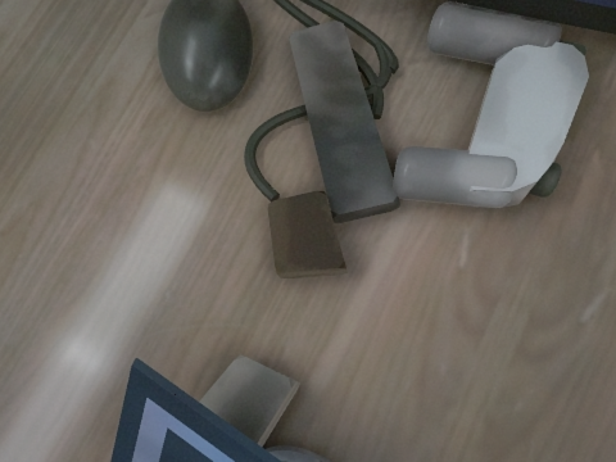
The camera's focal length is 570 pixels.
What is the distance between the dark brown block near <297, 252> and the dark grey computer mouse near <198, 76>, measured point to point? Around 0.157 m, point to point.
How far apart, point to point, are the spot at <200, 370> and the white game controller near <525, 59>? Around 0.310 m.
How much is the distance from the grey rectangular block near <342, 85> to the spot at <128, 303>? ~0.225 m
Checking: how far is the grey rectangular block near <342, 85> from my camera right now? Roughly 0.423 m from the viewpoint.
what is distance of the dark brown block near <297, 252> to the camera Roughly 0.384 m from the viewpoint.
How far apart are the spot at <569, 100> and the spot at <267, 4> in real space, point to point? Somewhere around 0.250 m.
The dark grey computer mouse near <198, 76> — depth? It's roughly 0.427 m from the lens.
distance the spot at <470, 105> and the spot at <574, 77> Roughly 0.072 m.
